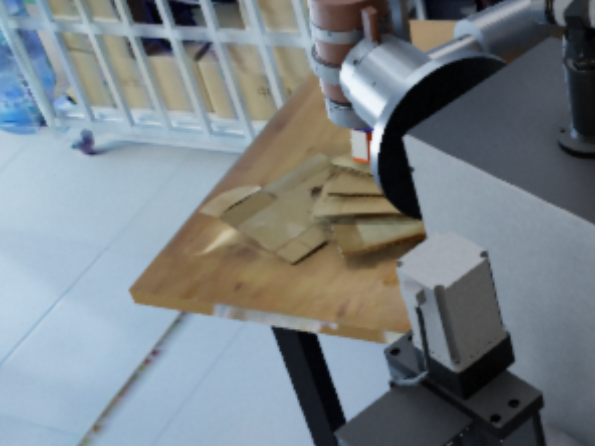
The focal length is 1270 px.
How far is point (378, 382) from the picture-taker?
2748mm

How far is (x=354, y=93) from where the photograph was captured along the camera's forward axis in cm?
130.7

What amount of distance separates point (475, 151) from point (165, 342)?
2.097m

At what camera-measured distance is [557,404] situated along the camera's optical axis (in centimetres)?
111.1

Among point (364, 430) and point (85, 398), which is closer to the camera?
point (364, 430)

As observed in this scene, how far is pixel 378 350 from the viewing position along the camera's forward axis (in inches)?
111.40

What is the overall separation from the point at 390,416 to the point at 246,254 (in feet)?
2.984

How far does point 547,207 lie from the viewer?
952 mm

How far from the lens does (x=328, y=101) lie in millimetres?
1412

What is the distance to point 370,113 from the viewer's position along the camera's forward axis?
1282mm

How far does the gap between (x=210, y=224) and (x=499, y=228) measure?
0.998 metres

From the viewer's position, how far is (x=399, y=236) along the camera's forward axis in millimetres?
1800

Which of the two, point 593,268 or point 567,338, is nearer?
point 593,268

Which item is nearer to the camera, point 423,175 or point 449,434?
point 449,434

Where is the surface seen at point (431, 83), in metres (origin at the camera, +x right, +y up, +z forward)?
(0.123, 0.129, 1.176)

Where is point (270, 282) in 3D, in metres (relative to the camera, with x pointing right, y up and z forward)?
(-0.039, -0.085, 1.825)

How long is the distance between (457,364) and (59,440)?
2.052m
